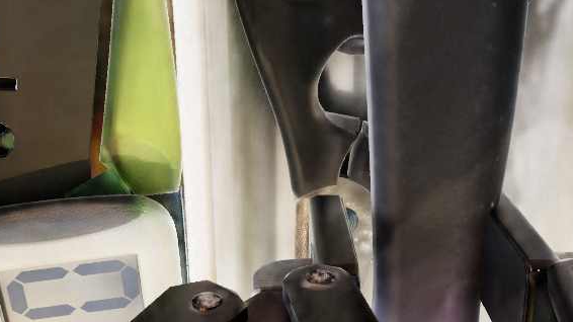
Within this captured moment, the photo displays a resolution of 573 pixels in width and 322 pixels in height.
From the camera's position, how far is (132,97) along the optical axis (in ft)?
0.603

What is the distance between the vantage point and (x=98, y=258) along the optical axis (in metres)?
0.185

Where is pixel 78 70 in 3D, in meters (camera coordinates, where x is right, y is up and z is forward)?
(-0.049, 0.021, 0.177)

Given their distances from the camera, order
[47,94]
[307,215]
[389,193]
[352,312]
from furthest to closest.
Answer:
[307,215] → [47,94] → [389,193] → [352,312]

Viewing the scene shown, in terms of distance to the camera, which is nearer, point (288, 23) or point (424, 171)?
point (424, 171)

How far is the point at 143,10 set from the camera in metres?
0.174

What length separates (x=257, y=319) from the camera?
0.402ft

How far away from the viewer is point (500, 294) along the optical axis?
0.148 meters

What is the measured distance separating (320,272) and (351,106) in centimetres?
7.9

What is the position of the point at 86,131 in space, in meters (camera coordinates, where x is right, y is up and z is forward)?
(-0.049, 0.007, 0.185)

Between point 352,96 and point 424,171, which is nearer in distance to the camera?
point 424,171

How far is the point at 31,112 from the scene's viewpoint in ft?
0.585

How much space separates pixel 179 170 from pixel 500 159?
0.083 meters

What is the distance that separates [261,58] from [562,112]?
7.5cm

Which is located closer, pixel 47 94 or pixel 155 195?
pixel 47 94

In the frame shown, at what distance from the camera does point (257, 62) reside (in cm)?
17.7

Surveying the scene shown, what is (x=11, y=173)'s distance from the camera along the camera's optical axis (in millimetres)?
184

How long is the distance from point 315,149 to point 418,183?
4.1cm

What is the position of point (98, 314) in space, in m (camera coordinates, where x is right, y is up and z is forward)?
(-0.048, -0.040, 0.194)

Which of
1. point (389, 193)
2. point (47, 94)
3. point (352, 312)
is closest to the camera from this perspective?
point (352, 312)

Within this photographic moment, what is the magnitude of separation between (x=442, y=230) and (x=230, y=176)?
59 millimetres

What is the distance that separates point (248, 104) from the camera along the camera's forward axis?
0.633 ft

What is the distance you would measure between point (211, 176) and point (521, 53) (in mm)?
66
